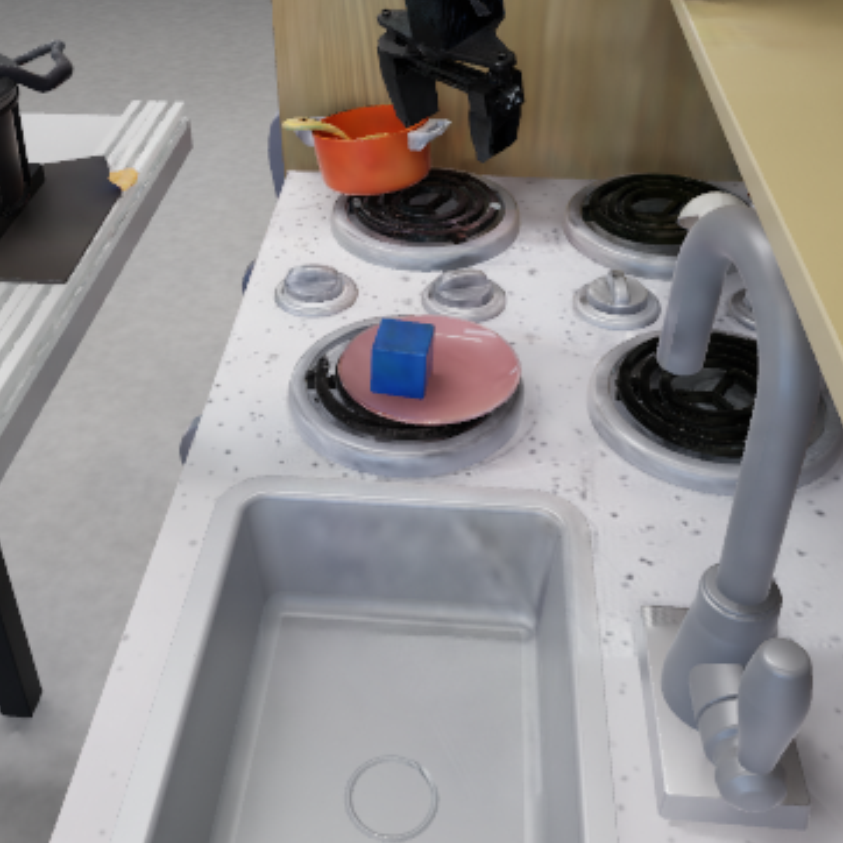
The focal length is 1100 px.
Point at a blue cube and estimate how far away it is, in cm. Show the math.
Position in the image: (404, 366)
Edge pixels: (396, 395), (407, 321)
Size in pixels = √((407 - 396)² + (395 - 321)²) = 75 px
Physical size ≈ 4.0 cm
Depth = focal length × physical size / size in pixels = 1100 × 4.0 / 75 = 58.7 cm
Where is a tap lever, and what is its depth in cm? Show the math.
Position in the image: (781, 669)
Edge pixels: (736, 706), (810, 706)
Size in pixels = 810 - 736 = 74 px
Physical size ≈ 2.3 cm
Depth = focal length × physical size / size in pixels = 1100 × 2.3 / 74 = 34.2 cm
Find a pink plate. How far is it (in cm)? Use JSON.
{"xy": [480, 357], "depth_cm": 61.1}
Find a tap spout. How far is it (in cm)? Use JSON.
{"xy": [746, 234], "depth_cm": 35.9}
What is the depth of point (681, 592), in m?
0.496
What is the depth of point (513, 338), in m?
0.665
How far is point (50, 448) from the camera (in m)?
1.522
